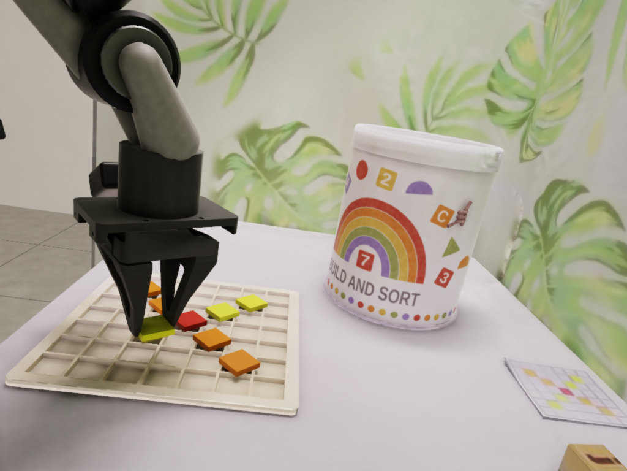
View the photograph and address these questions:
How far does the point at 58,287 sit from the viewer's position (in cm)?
202.8

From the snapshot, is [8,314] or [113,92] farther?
[8,314]

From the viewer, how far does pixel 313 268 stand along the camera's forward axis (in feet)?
2.189

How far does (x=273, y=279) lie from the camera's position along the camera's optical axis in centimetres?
60.5

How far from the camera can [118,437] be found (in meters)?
0.307

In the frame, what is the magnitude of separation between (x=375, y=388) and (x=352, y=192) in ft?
0.743

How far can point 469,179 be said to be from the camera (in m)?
0.478

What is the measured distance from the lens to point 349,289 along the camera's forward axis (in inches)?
21.28

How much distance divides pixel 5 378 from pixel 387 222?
14.56 inches

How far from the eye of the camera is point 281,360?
0.413m

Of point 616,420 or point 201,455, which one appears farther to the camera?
point 616,420

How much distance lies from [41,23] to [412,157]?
337mm

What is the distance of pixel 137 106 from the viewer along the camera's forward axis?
27.2cm

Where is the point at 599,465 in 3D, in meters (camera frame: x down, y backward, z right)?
(0.158, -0.310, 0.197)

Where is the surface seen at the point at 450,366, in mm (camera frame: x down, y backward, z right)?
(134, -461, 140)

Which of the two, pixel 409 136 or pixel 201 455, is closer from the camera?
pixel 201 455

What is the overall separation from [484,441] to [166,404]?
0.251 m
